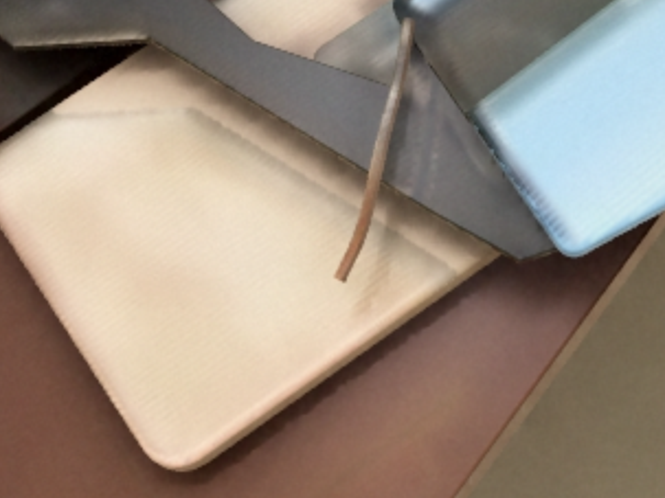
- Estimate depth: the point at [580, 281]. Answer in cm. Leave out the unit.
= 27.7
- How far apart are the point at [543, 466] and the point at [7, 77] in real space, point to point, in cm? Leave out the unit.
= 18.1
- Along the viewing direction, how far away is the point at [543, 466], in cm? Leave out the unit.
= 40.7
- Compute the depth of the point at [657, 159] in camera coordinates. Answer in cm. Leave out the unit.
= 26.0
